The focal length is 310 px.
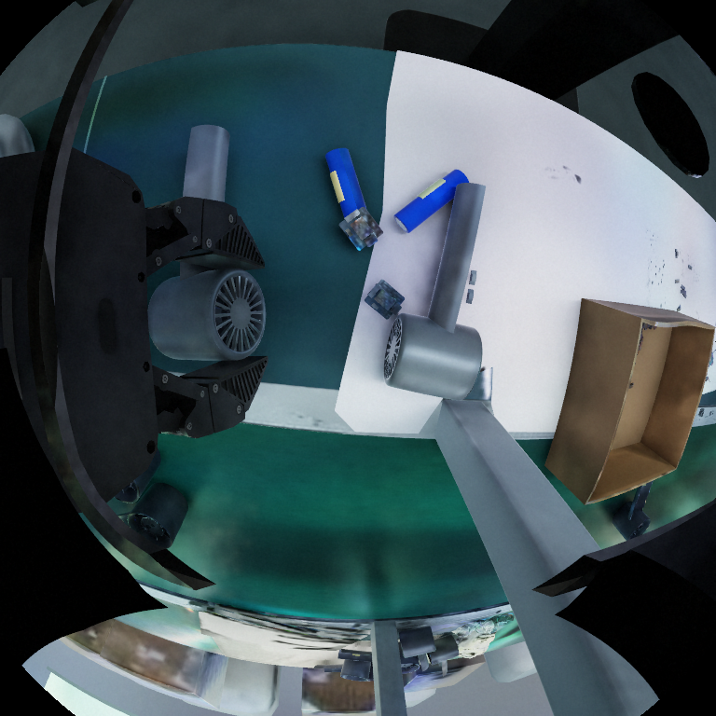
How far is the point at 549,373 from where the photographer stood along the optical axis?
0.954 ft

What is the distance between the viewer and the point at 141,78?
172 millimetres

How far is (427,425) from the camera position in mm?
300

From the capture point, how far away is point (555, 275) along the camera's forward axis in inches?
10.19

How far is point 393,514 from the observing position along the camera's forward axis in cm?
34.5

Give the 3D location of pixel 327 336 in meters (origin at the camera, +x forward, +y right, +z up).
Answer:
(0.268, -0.026, 0.019)

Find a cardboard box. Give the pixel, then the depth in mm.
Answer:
(622,447), 332 mm

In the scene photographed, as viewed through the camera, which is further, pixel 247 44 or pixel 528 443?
pixel 247 44

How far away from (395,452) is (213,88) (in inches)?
15.95

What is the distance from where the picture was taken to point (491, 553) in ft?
0.518

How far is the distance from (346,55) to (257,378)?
288 millimetres

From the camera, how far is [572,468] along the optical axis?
280mm

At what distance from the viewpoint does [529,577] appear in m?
0.117

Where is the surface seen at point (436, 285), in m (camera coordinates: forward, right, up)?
(0.228, 0.060, 0.055)

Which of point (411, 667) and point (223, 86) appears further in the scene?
point (411, 667)

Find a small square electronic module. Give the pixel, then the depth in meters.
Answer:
(362, 228), 0.220 meters

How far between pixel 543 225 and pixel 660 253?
21.3 cm

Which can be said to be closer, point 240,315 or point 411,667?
point 240,315

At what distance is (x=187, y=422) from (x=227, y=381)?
0.129ft
